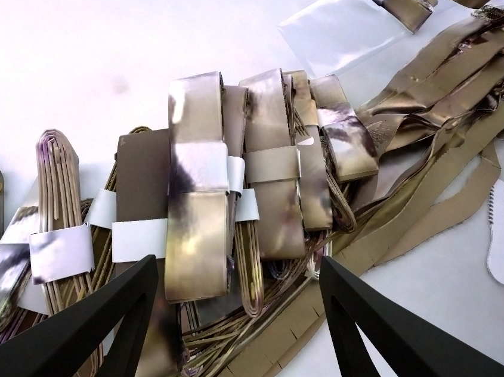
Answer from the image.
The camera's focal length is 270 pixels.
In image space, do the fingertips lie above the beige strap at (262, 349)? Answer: yes
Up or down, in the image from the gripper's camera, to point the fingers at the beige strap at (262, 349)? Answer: down
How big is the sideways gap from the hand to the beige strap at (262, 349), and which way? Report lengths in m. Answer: right 0.025 m
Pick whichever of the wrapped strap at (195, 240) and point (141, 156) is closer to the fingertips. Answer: the wrapped strap at (195, 240)
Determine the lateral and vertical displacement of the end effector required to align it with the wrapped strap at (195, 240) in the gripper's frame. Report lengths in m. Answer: left 0.032 m, then down 0.042 m
